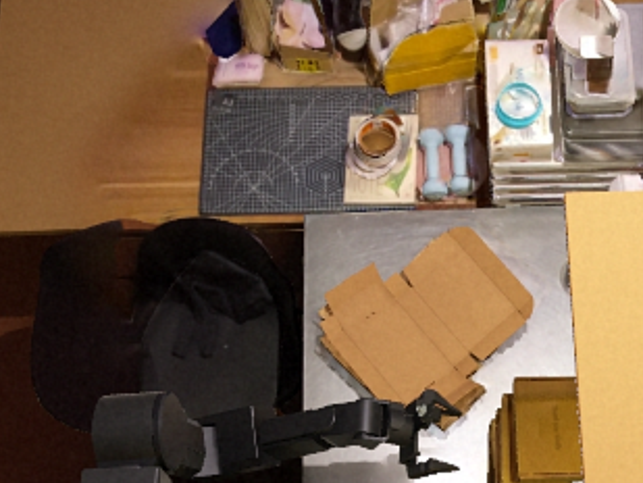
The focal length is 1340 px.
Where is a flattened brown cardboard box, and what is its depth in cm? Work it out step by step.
Position in the image: (452, 319)
Opposite edges: (358, 376), (498, 258)
Size in pixels = √((498 - 358)² + (376 - 258)²) = 183 px
Physical size ≈ 35.2 cm
Depth = focal length · physical size / size in pixels = 1340 · 35.2 / 183 = 257.7 cm
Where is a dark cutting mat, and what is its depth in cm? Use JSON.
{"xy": [284, 165], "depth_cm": 281.5}
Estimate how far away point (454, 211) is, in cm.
269.7
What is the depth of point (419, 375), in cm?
253.5
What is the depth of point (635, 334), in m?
1.770
